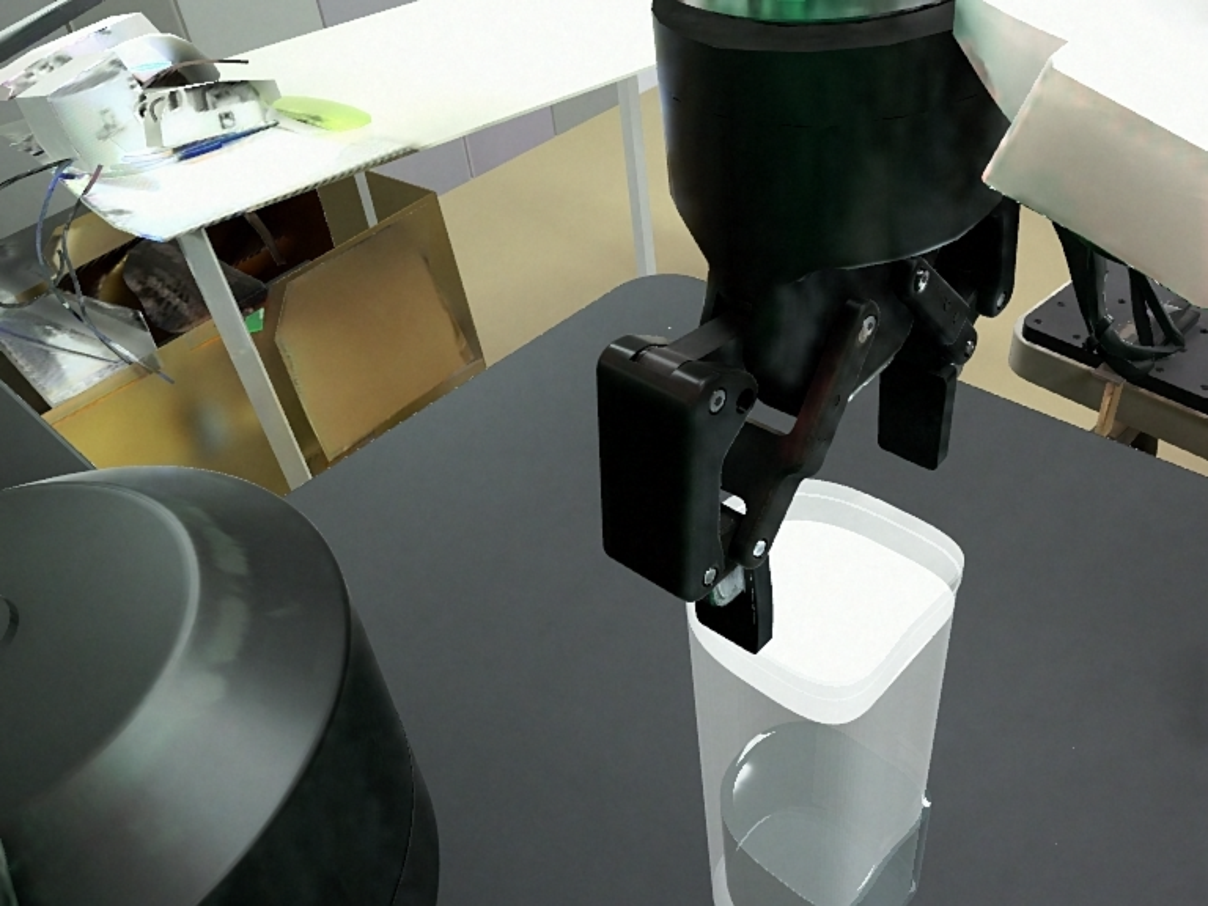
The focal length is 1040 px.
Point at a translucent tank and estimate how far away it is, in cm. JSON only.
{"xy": [810, 842], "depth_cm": 34.7}
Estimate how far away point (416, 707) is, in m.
0.564
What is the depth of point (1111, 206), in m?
0.137
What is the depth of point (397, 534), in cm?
67.2
